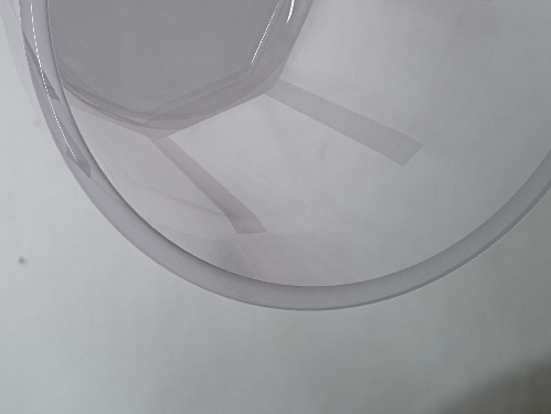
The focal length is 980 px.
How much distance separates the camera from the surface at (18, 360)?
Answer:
It's 20.9 cm away.
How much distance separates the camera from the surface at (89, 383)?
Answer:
It's 21.7 cm away.
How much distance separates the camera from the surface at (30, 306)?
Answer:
It's 20.6 cm away.
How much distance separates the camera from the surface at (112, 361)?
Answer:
It's 21.8 cm away.
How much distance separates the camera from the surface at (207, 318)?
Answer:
It's 22.5 cm away.
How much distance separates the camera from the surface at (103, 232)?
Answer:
It's 20.9 cm away.
